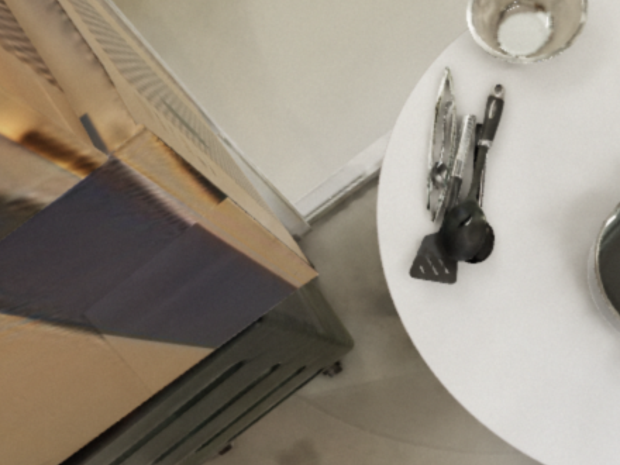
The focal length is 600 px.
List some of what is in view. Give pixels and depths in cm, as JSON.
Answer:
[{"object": "kitchen utensils", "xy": [433, 243], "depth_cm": 103.0}, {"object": "steel spoon", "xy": [437, 176], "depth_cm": 106.3}]

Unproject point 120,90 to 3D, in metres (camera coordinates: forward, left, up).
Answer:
(0.394, 0.124, 0.093)

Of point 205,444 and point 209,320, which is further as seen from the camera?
point 205,444

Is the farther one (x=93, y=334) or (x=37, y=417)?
(x=37, y=417)

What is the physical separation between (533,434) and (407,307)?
10.90 inches

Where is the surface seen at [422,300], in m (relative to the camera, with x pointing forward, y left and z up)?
(1.032, -0.192, -0.117)

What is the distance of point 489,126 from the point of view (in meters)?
1.043

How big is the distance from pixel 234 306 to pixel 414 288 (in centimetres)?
38.7

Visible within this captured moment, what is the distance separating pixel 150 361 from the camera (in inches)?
29.62

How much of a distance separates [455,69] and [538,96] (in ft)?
0.514

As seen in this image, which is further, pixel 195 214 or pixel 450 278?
pixel 450 278

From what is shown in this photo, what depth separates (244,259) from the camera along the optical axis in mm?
657

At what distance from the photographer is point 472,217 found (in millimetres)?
1039

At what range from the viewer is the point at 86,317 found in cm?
54.5

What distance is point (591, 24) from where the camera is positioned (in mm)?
1074

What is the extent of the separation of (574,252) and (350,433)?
0.949 meters

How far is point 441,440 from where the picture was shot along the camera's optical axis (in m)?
1.652

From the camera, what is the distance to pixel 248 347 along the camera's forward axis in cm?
97.4
